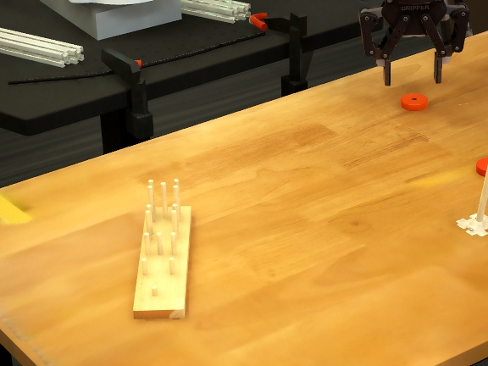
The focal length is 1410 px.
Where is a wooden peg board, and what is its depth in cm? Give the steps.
Pixel: (172, 239)
Endpoints: (140, 248), (188, 251)
Size in the image = √((188 - 140)² + (251 - 248)²) = 48 px
True size ≈ 5.4 cm
Distance from the camera = focal length · true size / size in the image = 1410 · 5.4 / 48 = 158.6 cm
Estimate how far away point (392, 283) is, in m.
1.492
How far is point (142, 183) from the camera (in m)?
1.701
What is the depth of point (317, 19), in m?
2.102
